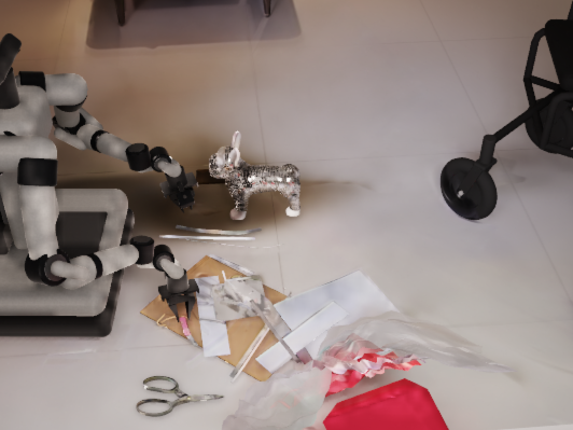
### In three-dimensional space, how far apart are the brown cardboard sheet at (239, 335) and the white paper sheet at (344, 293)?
Straight line: 0.33 meters.

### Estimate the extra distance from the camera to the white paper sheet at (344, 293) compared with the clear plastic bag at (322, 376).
My estimate is 0.46 meters.

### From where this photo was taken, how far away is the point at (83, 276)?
Roughly 1.96 meters from the viewpoint.

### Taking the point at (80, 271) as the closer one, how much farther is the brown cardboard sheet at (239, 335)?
Looks like 0.30 meters.

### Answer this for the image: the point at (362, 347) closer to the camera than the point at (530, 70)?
Yes

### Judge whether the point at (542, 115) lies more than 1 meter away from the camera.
Yes

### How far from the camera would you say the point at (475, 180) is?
Roughly 2.51 meters from the viewpoint.

